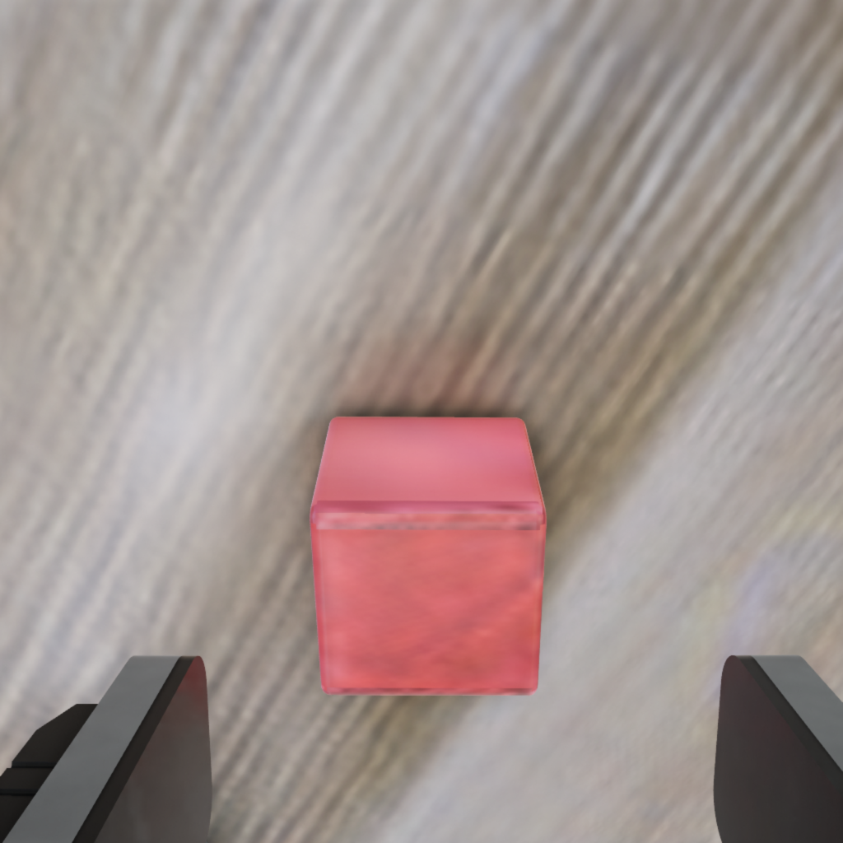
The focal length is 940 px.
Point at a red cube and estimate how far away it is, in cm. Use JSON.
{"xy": [410, 547], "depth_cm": 11.5}
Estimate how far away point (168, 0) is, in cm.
11.8
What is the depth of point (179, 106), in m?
0.123
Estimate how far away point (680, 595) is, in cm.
15.5
